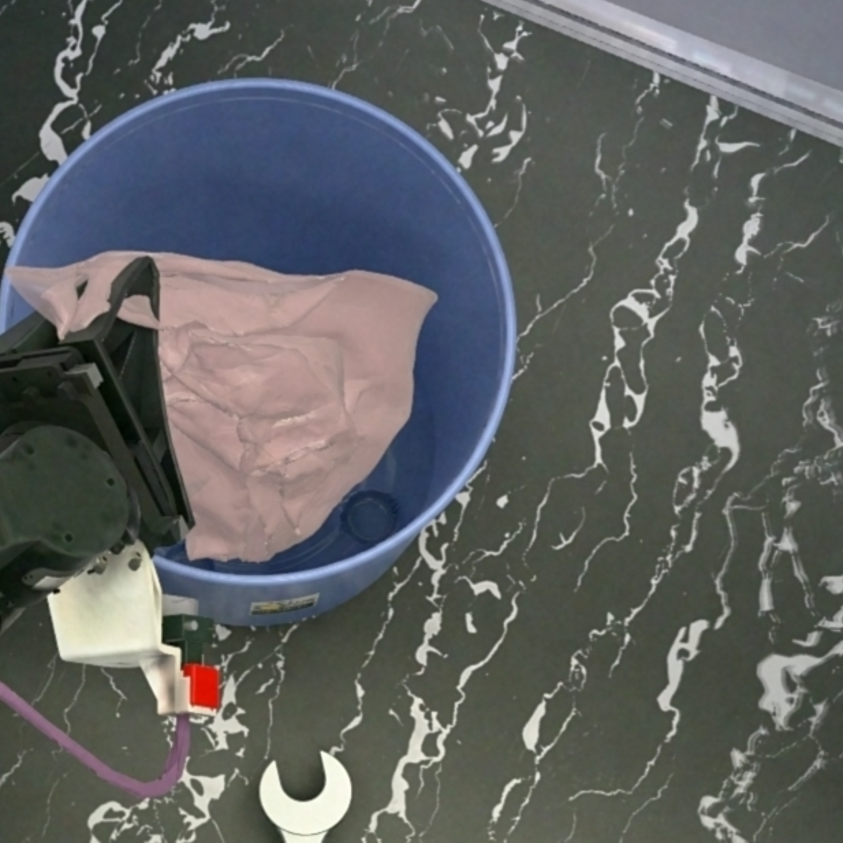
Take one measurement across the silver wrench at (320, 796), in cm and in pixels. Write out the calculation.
Actual span ≈ 4.7 cm
Edge pixels: (262, 808), (352, 790)
Span in the image = sqrt((352 - 262)^2 + (808 - 790)^2) = 92 px
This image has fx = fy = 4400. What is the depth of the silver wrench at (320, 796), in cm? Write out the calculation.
Distance from the camera = focal length * actual span / span in the image = 4400 * 4.7 / 92 = 224.8 cm
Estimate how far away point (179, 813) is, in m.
2.30
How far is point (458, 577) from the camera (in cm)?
233.1
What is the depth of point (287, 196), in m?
2.24
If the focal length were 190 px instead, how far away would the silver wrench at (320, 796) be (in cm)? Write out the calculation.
Distance from the camera = focal length * actual span / span in the image = 190 * 4.7 / 92 = 9.7 cm
